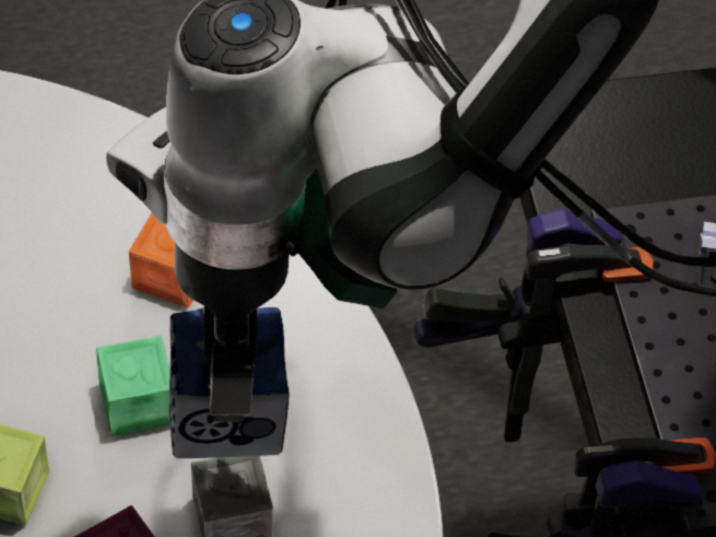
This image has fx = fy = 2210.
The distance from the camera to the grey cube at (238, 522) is 1.7 m.
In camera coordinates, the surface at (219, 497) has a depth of 1.7 m.
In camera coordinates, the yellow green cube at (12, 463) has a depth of 1.7 m.
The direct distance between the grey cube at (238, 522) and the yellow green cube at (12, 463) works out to 0.2 m.
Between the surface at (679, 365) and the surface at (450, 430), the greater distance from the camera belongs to the surface at (450, 430).
